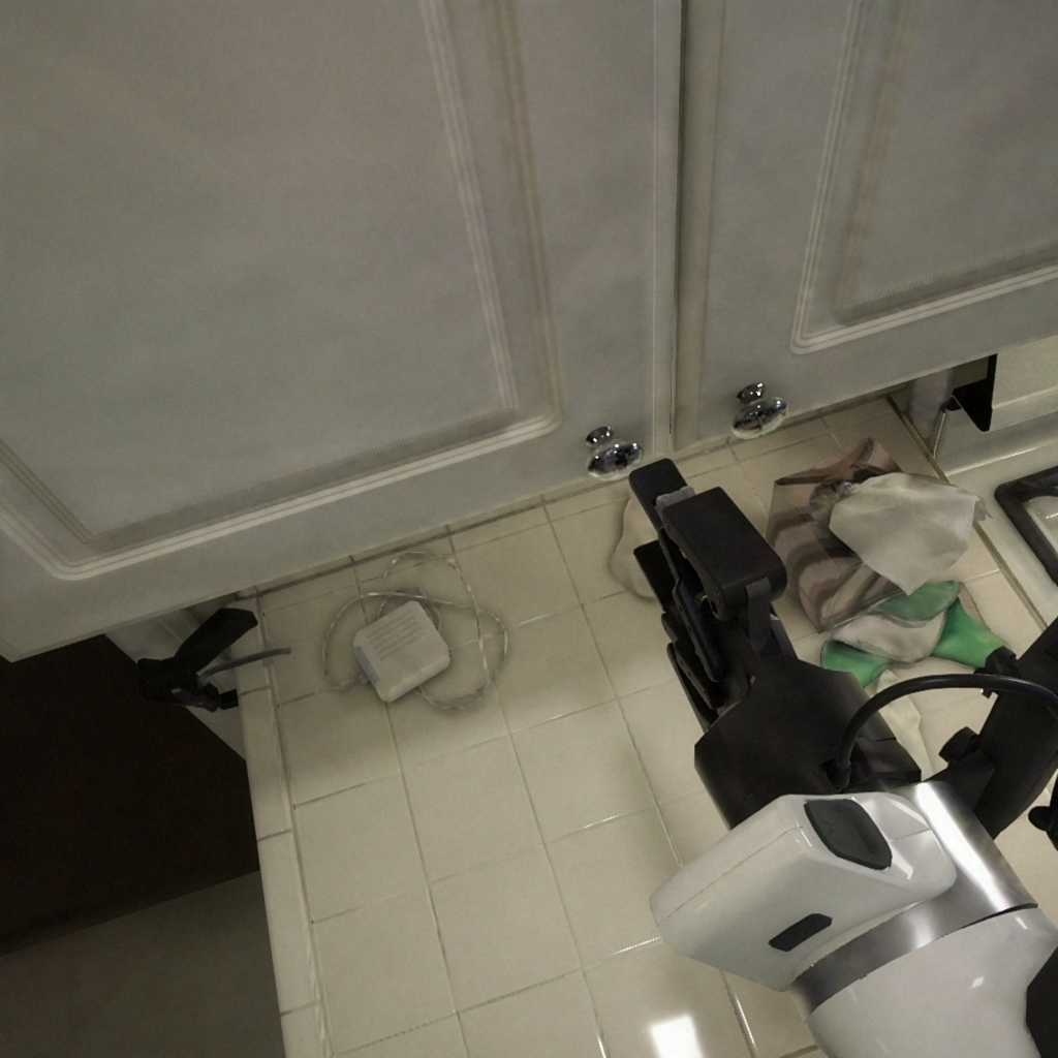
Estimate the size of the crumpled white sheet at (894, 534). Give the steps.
Physical size ≈ 9.5 cm
Edges: (868, 565), (942, 479)
Size in the image = √((942 - 868)² + (565 - 479)²) = 113 px
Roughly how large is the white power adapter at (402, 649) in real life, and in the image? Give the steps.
Physical size ≈ 8.1 cm
Edges: (365, 672), (435, 630)
Size in the image = √((435 - 365)² + (672 - 630)²) = 82 px
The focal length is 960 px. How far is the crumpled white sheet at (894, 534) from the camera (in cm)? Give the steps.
Depth = focal length × physical size / size in the image = 960 × 9.5 / 113 = 80.7 cm
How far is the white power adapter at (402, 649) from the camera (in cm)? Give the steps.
Depth = focal length × physical size / size in the image = 960 × 8.1 / 82 = 94.8 cm
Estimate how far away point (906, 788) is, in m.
0.324
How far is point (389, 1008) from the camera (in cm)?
82.5
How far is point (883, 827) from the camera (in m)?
0.306
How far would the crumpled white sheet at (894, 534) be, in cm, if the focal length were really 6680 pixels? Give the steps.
Depth = focal length × physical size / size in the image = 6680 × 9.5 / 113 = 561.6 cm
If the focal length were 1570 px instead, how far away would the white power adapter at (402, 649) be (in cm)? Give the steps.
Depth = focal length × physical size / size in the image = 1570 × 8.1 / 82 = 155.1 cm
